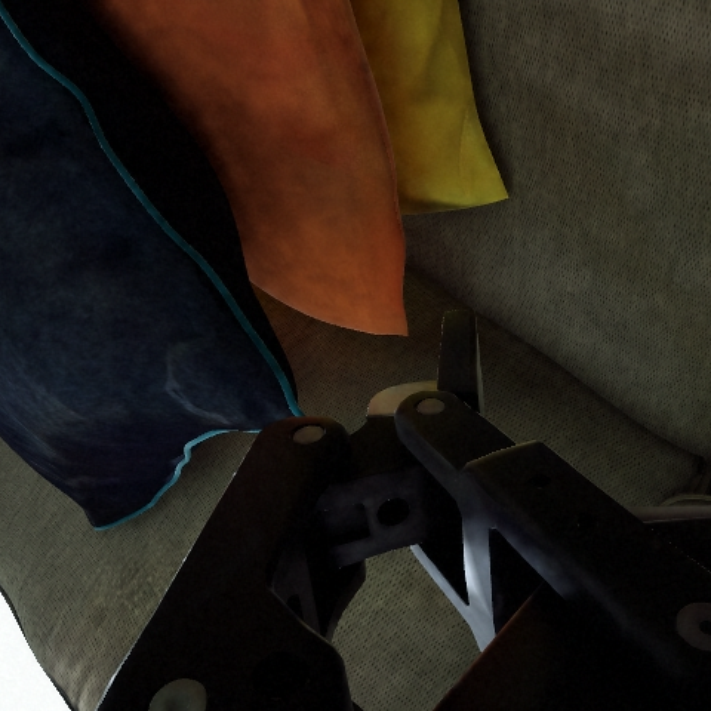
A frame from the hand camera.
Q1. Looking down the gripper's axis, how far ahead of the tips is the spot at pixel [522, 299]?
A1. About 0.418 metres.

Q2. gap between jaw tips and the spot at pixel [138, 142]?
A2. About 0.339 metres.

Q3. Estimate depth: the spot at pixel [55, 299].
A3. About 0.388 metres.

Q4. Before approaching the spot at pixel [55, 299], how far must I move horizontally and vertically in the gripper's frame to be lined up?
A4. Left: 0.237 metres; down: 0.078 metres.

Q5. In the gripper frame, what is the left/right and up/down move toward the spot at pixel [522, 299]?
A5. Right: 0.011 metres; down: 0.166 metres.

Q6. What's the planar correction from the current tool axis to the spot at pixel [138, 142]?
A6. Left: 0.210 metres; down: 0.015 metres.

